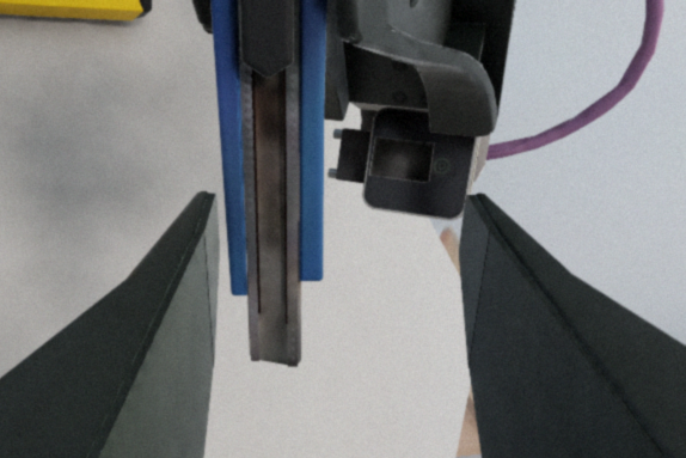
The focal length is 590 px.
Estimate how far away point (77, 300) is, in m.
0.276
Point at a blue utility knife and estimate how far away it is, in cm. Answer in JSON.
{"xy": [256, 40], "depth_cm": 9.1}
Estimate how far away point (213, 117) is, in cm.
40.1
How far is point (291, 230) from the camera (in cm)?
10.9
